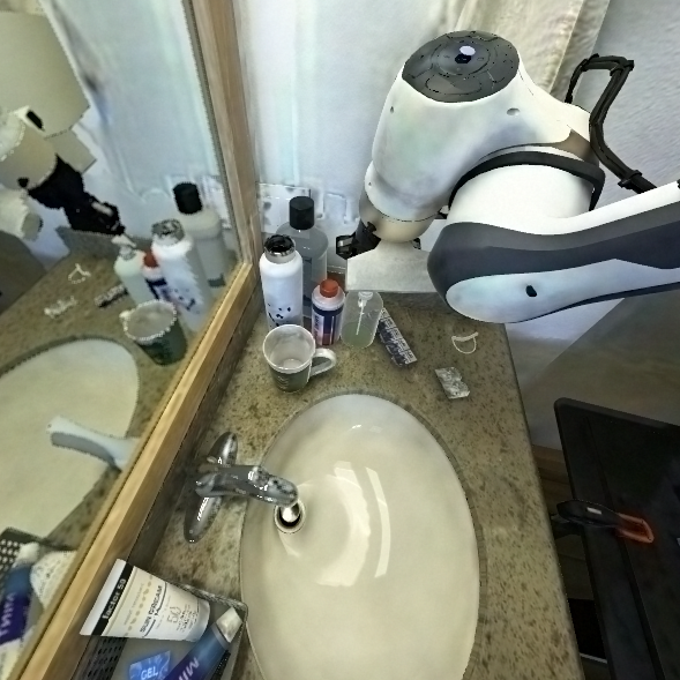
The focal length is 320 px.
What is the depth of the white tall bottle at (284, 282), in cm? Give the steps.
True size ≈ 6.8 cm
Opposite edges: (262, 283), (302, 282)
Size in pixels = √((302 - 262)² + (283 - 282)²) = 40 px
Distance = focal length × true size / size in pixels = 320 × 6.8 / 40 = 54.4 cm
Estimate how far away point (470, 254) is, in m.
0.217
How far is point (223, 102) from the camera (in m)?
0.420
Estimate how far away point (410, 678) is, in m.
0.424
